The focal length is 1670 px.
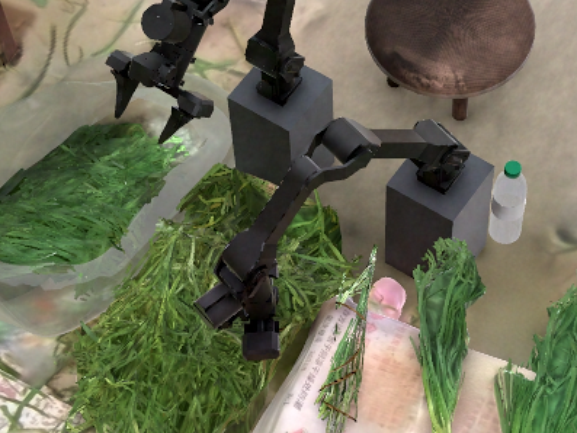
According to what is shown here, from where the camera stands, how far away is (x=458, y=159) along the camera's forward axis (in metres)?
2.872

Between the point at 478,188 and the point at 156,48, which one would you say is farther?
the point at 478,188

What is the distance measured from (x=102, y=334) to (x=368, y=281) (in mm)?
543

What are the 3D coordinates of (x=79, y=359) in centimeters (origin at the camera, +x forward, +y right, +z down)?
(311.4, -39.0, 26.6)

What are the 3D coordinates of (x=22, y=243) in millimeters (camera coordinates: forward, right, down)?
(3145, -500, 51)

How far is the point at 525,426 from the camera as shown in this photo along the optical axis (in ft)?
8.866

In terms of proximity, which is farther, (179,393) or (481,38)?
(481,38)

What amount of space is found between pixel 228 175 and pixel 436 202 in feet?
1.378

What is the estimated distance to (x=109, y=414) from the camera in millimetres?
3038

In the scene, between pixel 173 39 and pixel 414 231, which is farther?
pixel 414 231

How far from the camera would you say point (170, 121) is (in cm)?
266.1

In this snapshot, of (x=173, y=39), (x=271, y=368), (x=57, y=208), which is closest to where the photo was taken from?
(x=173, y=39)

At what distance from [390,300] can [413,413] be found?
1.304 ft

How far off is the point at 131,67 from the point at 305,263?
61.2 cm

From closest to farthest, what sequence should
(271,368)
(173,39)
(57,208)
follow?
(173,39) → (271,368) → (57,208)

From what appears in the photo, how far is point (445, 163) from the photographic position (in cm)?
285.3

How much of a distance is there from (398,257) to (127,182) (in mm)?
552

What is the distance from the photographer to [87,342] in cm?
313.5

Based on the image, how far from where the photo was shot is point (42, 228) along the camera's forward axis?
317.9 centimetres

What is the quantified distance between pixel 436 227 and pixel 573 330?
0.329m

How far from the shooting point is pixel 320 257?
3048mm

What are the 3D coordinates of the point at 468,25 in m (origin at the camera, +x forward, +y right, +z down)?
(3.273, 0.352, -0.374)

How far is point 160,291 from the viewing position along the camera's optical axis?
3.015 metres
